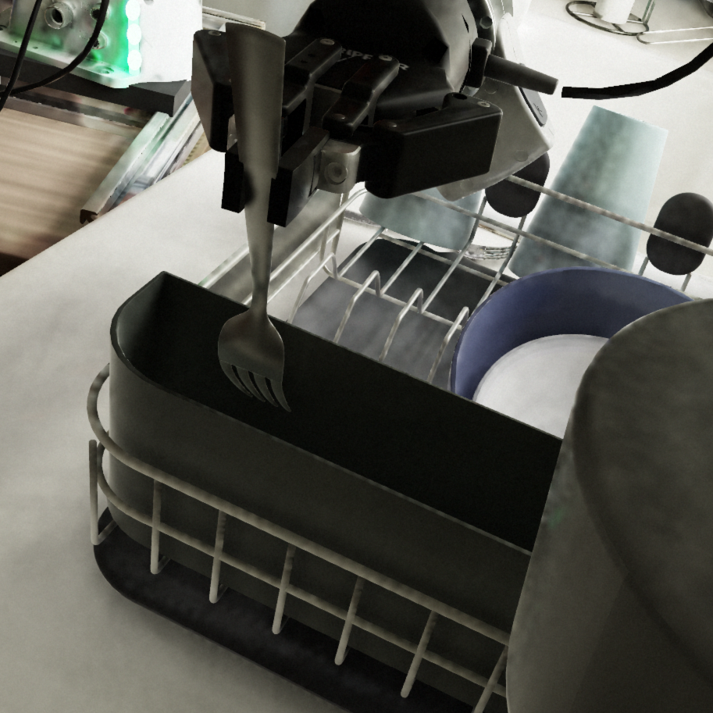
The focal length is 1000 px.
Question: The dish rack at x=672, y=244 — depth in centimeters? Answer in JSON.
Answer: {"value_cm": 68.4}

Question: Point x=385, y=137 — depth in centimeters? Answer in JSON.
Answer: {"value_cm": 35.4}

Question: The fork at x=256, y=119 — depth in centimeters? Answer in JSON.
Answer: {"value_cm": 31.2}

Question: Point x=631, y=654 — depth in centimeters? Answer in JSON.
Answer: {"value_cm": 15.8}

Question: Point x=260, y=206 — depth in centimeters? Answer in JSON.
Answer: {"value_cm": 34.0}

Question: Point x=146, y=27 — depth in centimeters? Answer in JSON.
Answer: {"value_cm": 98.5}

